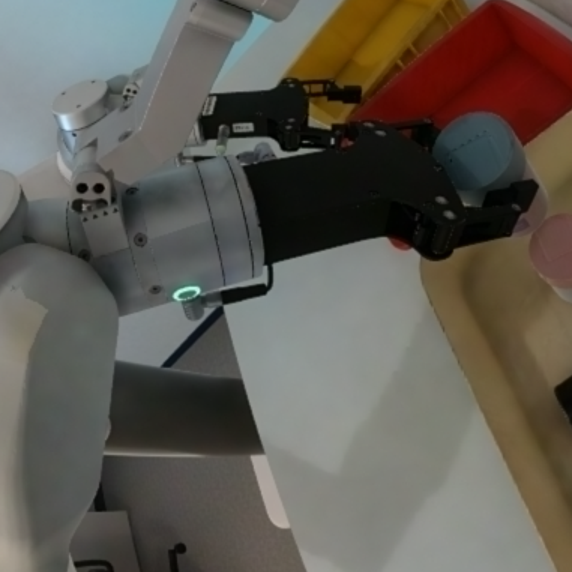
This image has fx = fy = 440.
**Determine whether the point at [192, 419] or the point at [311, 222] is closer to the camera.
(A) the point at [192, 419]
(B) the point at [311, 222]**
B

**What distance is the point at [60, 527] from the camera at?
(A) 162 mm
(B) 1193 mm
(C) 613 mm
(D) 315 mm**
A

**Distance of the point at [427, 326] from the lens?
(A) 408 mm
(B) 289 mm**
A

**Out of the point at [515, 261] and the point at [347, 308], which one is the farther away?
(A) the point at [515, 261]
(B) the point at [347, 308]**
B

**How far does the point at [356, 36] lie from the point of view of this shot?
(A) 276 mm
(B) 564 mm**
B

